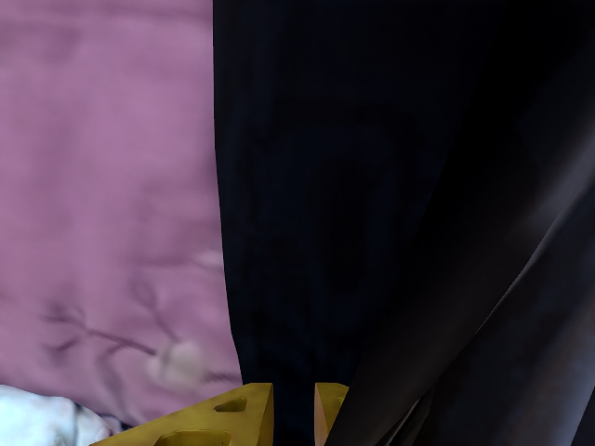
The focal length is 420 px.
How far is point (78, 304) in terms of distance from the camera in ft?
0.57

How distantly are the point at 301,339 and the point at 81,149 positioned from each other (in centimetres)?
10.2

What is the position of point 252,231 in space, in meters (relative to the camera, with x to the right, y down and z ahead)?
(-0.011, 0.002, 0.105)

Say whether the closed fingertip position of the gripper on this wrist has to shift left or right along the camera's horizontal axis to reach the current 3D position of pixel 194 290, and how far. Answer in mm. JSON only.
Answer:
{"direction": "left", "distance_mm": 38}

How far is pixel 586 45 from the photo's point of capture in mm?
23

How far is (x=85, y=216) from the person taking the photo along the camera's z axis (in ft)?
0.51

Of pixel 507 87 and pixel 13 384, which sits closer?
pixel 507 87

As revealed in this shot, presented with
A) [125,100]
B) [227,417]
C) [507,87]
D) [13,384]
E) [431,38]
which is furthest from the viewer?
[13,384]

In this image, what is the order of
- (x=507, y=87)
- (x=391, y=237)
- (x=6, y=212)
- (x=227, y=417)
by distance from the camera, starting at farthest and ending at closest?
(x=6, y=212), (x=391, y=237), (x=227, y=417), (x=507, y=87)

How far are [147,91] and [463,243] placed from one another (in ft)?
0.43

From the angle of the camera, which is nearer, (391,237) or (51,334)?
(391,237)

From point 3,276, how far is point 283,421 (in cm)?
13.4

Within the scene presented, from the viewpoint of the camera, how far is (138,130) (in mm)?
137

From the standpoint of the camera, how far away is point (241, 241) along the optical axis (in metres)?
0.10

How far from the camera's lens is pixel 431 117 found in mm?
98

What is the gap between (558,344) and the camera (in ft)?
0.17

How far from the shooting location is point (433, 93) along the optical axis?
9.6 cm

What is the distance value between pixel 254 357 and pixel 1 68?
0.436 ft

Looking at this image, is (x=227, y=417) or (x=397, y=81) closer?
(x=227, y=417)

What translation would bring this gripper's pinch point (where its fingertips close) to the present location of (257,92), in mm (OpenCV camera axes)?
(-8, -67, 1)

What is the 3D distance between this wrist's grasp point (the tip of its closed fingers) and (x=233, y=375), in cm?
7.9

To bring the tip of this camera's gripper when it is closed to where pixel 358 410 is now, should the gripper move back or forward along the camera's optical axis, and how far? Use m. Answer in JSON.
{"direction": "back", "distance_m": 0.057}

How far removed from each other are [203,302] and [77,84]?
89 mm

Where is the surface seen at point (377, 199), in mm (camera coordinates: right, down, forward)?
(21, -6, 108)

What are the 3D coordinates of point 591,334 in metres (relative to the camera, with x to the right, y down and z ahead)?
(0.041, 0.016, 0.059)

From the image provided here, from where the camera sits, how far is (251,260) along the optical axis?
10.7cm

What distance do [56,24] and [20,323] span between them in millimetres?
128
